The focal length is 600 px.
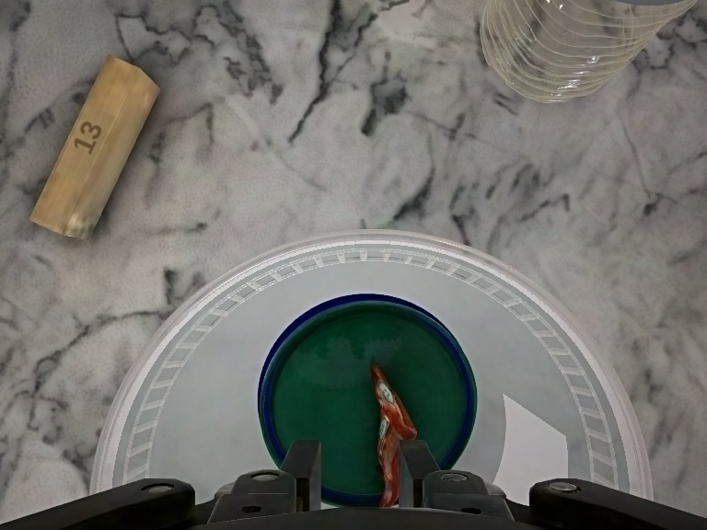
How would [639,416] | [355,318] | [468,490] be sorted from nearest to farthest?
[468,490] < [355,318] < [639,416]

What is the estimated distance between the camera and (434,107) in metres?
0.268

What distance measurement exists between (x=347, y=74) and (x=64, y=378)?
18.3cm

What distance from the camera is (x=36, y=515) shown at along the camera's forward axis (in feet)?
0.304

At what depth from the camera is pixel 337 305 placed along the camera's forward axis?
23.7 centimetres

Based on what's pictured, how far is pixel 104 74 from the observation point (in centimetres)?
24.4

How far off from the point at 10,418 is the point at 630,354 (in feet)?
0.889

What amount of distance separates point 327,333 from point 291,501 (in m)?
0.149

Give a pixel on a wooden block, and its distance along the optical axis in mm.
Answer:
[98,145], 243 mm

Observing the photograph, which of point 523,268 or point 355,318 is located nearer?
point 355,318

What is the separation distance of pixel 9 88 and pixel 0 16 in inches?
1.33

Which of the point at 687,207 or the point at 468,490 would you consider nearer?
the point at 468,490

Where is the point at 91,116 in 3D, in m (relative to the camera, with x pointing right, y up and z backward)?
(-0.106, 0.060, -0.244)

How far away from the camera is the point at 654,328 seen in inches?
10.29

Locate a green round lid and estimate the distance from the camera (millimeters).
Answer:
(354, 338), 237 millimeters

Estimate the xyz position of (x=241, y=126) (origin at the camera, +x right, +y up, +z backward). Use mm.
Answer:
(-50, 62, -269)

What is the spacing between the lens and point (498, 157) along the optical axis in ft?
0.873

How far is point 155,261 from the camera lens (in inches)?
10.48

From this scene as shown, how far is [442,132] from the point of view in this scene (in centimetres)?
26.7
